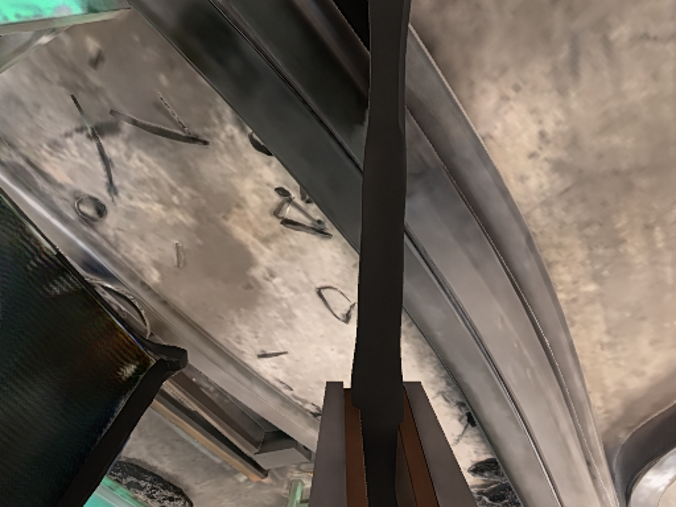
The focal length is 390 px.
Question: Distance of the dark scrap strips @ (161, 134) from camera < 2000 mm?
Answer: yes

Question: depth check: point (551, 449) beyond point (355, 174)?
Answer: yes

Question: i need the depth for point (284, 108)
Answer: roughly 635 mm

